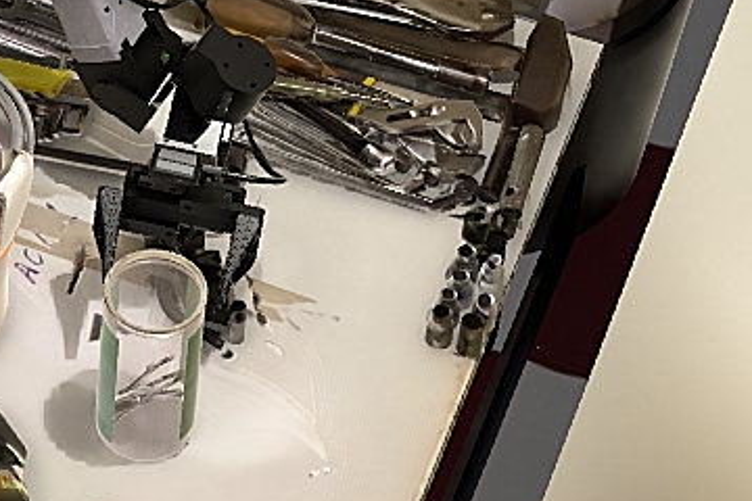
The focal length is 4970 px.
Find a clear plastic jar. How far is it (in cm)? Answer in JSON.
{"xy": [138, 374], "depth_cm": 407.2}
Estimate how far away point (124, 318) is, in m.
4.034
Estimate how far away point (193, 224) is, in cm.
418.7
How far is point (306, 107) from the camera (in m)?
4.399
